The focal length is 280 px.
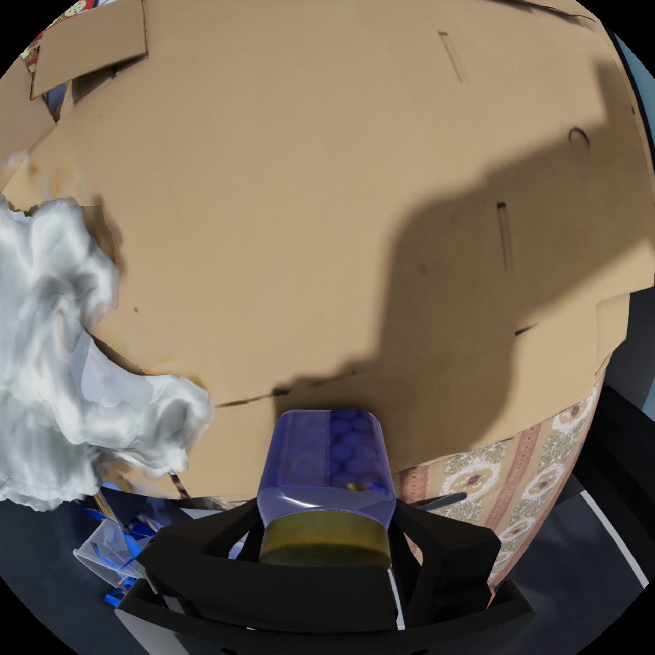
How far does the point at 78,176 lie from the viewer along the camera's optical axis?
0.363ft

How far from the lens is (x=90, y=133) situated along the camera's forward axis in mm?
102

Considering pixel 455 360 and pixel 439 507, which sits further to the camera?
pixel 439 507

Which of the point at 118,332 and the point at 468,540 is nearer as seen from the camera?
the point at 468,540

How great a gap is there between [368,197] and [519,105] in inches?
4.65

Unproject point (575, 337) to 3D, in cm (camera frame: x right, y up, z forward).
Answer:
(17.6, -0.7, 14.6)

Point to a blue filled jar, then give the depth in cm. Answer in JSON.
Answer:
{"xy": [303, 430], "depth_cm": 13.9}

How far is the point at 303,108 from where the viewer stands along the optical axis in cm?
11.0

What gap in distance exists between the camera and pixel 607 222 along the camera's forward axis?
11.9 centimetres

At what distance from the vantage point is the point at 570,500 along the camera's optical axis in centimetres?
72.7

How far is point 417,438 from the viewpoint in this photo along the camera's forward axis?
0.166 m

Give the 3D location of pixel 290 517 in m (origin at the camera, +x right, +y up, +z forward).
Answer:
(-0.015, -0.075, 0.095)

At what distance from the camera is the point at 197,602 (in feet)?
0.134

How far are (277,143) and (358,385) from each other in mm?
137

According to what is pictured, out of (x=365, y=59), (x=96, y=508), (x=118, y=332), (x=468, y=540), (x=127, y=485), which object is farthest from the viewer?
(x=96, y=508)

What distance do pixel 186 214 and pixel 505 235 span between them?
0.172 m

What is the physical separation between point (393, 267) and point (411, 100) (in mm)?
92

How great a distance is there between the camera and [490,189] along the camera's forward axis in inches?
4.81
